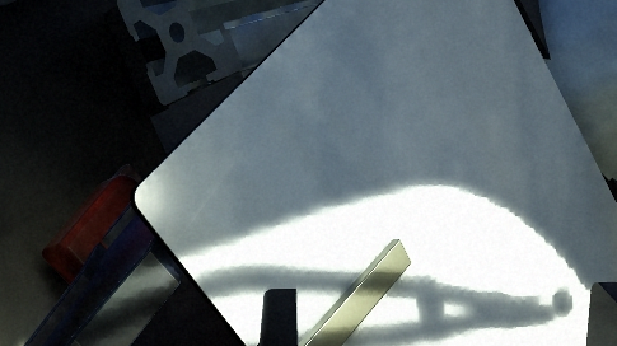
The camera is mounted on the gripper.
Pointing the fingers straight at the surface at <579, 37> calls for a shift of eleven centimetres right and four centimetres up.
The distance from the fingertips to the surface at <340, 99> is ten centimetres.
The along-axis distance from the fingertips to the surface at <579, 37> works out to twenty-three centimetres.
